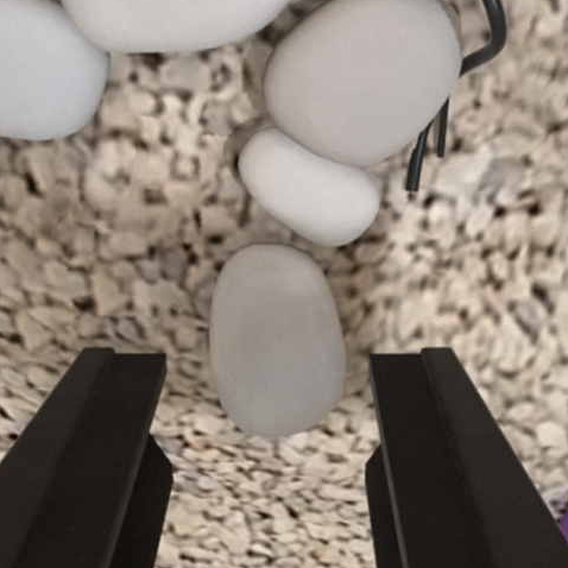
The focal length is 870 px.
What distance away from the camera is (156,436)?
16.1cm

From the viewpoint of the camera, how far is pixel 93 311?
0.468ft

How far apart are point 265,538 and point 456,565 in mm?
107

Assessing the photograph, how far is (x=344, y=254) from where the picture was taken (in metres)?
0.141

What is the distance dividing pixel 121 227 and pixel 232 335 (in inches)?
0.97

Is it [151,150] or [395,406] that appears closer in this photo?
[395,406]

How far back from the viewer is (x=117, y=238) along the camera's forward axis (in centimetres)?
13.7

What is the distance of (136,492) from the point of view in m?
0.116

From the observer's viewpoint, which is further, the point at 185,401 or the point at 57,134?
the point at 185,401

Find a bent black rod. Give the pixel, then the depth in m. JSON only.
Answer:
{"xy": [494, 16], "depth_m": 0.108}

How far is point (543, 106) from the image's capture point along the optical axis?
13.9 cm

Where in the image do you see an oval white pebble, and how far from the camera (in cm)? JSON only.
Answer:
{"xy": [289, 309], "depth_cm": 13.0}

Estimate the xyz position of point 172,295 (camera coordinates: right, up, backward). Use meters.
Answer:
(-0.018, -0.002, -0.141)

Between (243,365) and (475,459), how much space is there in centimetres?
4.6

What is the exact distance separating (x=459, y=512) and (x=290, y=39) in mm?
66

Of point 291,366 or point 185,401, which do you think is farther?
point 185,401

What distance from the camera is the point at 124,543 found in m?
0.107

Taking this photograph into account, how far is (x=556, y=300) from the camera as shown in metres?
0.153

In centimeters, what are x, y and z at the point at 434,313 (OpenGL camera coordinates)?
(2.6, -0.5, -15.0)
